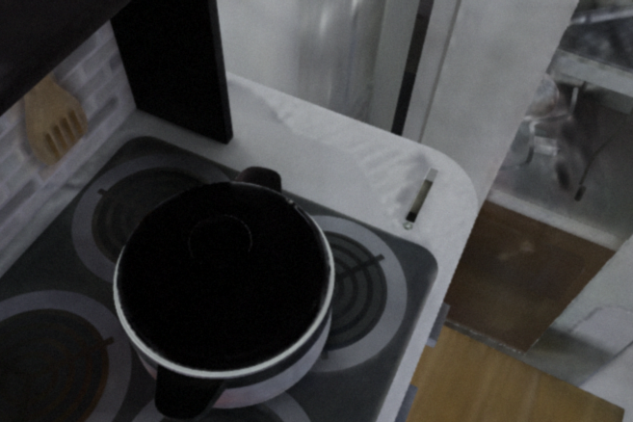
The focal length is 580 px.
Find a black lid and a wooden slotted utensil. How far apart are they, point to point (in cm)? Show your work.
Black lid: at (265, 259), depth ≈ 31.1 cm
Wooden slotted utensil: at (52, 138), depth ≈ 38.3 cm
Difference in the image plane ≈ 16.7 cm
Depth difference = 38.3 − 31.1 = 7.2 cm
Straight-line distance = √(difference in the image plane² + depth difference²) = √(16.7² + 7.2²) = 18.2 cm
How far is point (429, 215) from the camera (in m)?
0.429
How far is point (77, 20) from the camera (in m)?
0.211
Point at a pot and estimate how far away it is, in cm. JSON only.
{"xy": [198, 397], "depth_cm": 29.0}
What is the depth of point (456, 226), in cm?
42.4
